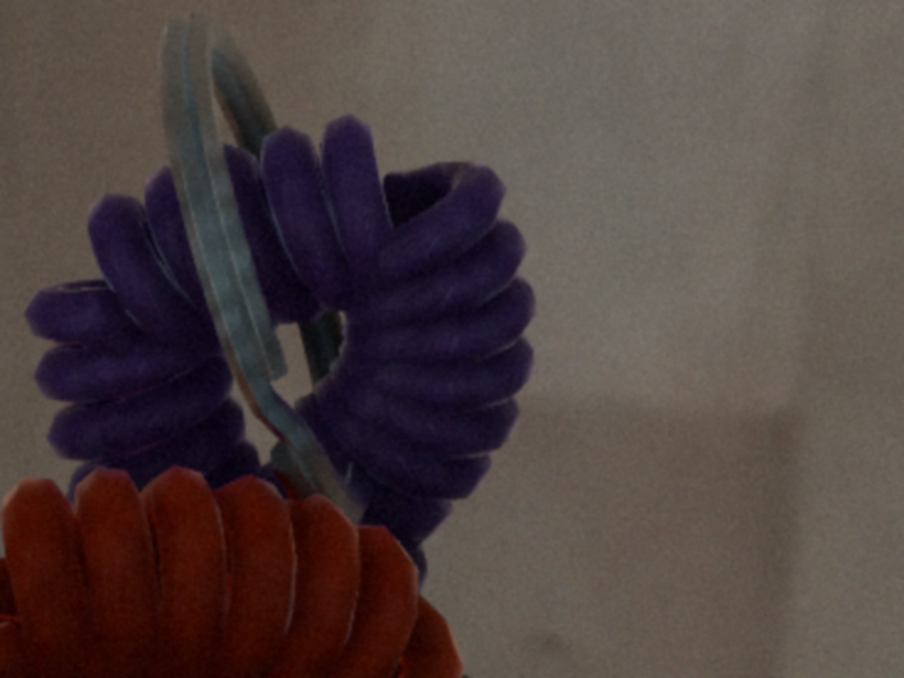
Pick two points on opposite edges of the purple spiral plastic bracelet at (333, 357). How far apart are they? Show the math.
Real span ~ 2.2 cm
Edges: (88, 234), (503, 442)
Span in pixels = sqrt((503 - 88)**2 + (442 - 234)**2) = 464 px
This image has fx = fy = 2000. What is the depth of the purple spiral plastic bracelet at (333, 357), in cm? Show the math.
Distance from the camera = focal length * real span / span in pixels = 2000 * 2.2 / 464 = 9.5 cm
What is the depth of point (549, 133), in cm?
20.7
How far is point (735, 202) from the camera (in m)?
0.208
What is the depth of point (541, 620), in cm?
21.7
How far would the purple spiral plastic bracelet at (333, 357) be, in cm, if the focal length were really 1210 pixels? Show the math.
Distance from the camera = focal length * real span / span in pixels = 1210 * 2.2 / 464 = 5.7 cm
